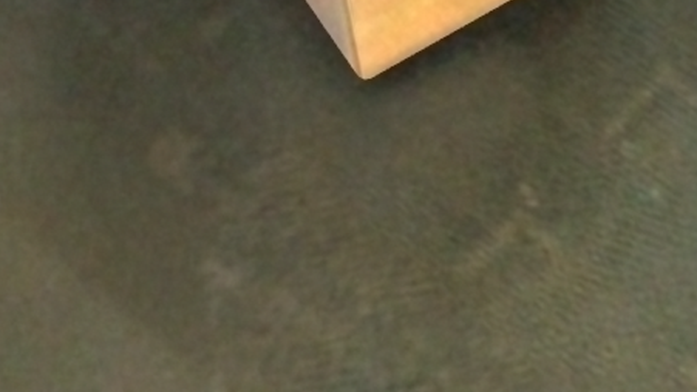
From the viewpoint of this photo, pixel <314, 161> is 32.3 cm away.
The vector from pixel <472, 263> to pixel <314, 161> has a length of 3.8 cm.
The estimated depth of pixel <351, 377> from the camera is 30.4 cm.
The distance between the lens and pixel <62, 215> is 32.5 cm.
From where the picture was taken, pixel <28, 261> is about 32.1 cm away.
